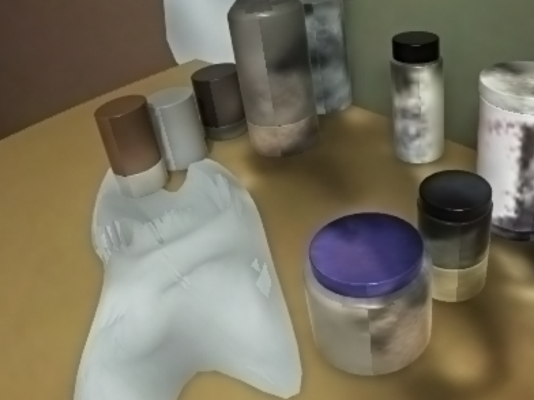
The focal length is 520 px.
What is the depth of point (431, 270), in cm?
32.0
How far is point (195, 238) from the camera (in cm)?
45.7
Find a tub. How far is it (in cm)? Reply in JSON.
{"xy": [360, 313], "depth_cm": 29.9}
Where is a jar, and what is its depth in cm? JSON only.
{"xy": [459, 227], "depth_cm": 33.8}
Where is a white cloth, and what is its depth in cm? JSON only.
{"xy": [191, 313], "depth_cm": 37.8}
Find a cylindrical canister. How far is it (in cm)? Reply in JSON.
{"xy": [530, 176], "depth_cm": 38.8}
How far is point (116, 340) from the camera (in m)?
0.363
